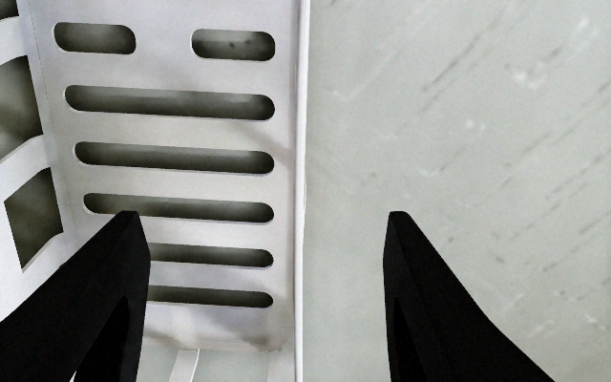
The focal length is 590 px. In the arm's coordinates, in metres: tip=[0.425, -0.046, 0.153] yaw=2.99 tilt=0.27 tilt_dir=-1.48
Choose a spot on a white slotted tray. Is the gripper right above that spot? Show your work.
White slotted tray: pixel (169, 38)
Going straight down, the gripper lands at: (298, 85)
Offset right in the picture ≈ -0.038 m
Offset up in the picture ≈ 0.013 m
Picture right, in the arm's axes = (cos(yaw), sin(yaw)) = (cos(2.99), sin(2.99)) = (-0.989, 0.151)
Picture up, in the arm's axes = (-sin(yaw), cos(yaw)) = (-0.151, -0.989)
Move = offset right * picture right + offset up * picture up = -0.038 * (-0.989, 0.151) + 0.013 * (-0.151, -0.989) = (0.036, -0.019) m
New position = tip + move = (0.425, -0.046) + (0.036, -0.019) = (0.461, -0.065) m
Distance to move = sqrt(0.036^2 + (-0.019)^2) = 0.041 m
Lined up (within 0.02 m)? 0.041 >= 0.02, so no
